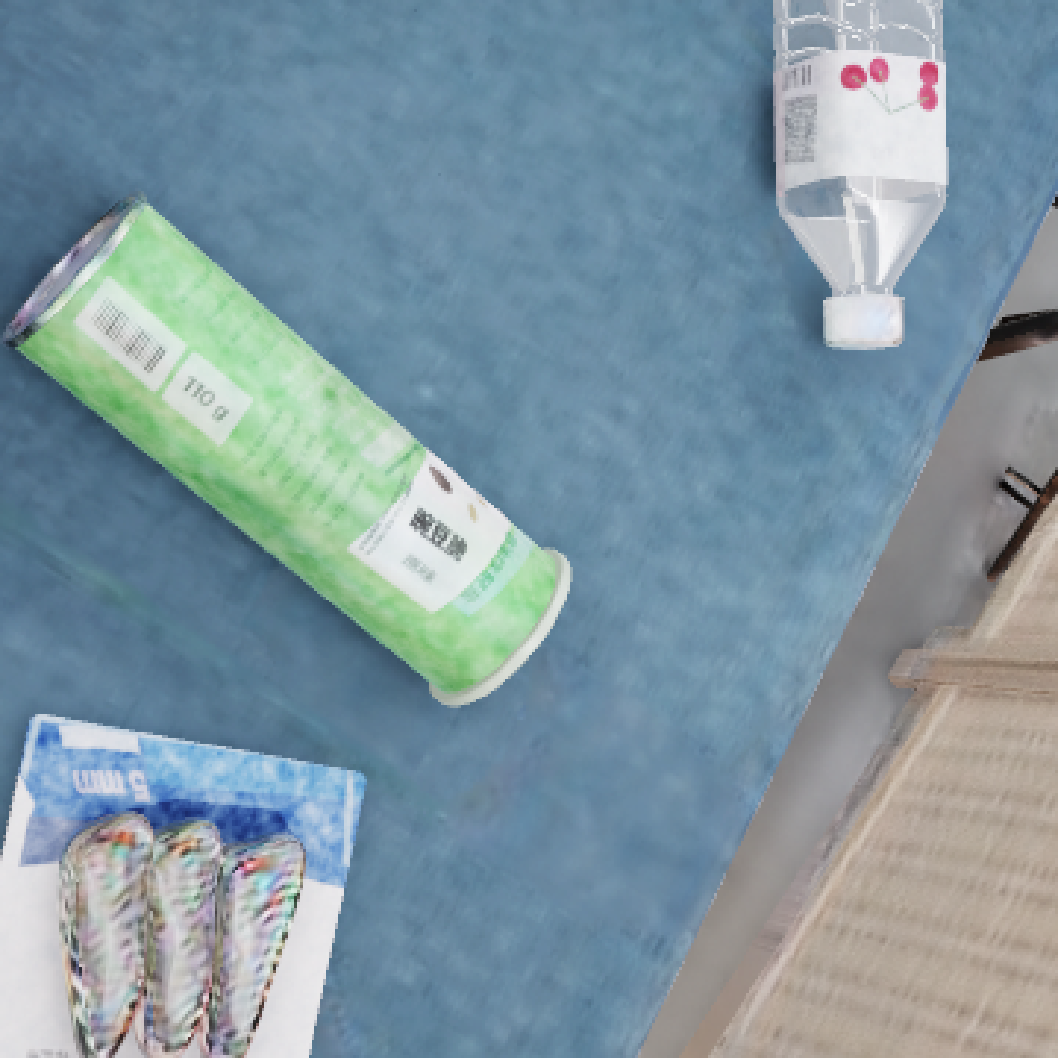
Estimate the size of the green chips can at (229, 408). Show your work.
True span ≈ 20.2 cm
Endpoints: (60, 258), (508, 656)
Span in the image = sqrt((508 - 60)^2 + (656 - 258)^2) = 599 px
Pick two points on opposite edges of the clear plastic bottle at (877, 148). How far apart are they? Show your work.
True span ≈ 7.1 cm
Endpoints: (776, 148), (946, 148)
Span in the image = 946 - 776 = 170 px
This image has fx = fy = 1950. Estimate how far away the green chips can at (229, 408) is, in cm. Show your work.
Distance from the camera = focal length * true span / span in the image = 1950 * 20.2 / 599 = 65.8 cm
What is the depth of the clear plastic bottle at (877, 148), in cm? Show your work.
Distance from the camera = focal length * true span / span in the image = 1950 * 7.1 / 170 = 81.4 cm
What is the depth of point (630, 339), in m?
0.797
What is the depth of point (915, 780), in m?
1.686
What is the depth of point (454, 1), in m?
0.758
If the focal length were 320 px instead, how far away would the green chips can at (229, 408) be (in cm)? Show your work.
Distance from the camera = focal length * true span / span in the image = 320 * 20.2 / 599 = 10.8 cm
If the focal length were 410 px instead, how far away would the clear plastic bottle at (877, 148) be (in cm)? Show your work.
Distance from the camera = focal length * true span / span in the image = 410 * 7.1 / 170 = 17.1 cm
